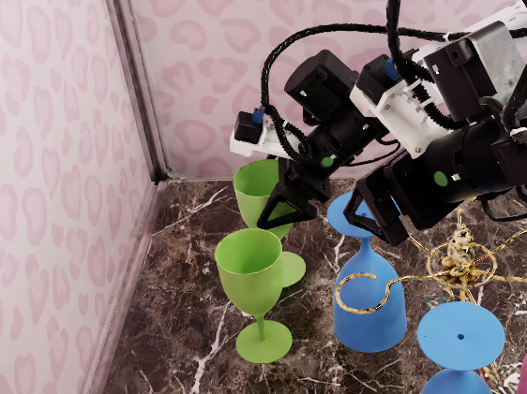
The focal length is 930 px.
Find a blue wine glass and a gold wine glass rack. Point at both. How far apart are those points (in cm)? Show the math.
Blue wine glass: pixel (453, 330), depth ≈ 81.1 cm
Gold wine glass rack: pixel (459, 267), depth ≈ 88.4 cm
Offset in the image plane ≈ 5.1 cm
Depth offset = 88.4 − 81.1 = 7.3 cm
Distance = √(offset in the image plane² + depth offset²) = √(5.1² + 7.3²) = 8.9 cm
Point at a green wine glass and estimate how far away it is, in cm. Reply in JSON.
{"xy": [260, 343], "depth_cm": 121.6}
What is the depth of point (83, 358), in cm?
123.3
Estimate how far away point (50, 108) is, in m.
1.160
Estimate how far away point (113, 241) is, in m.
1.373
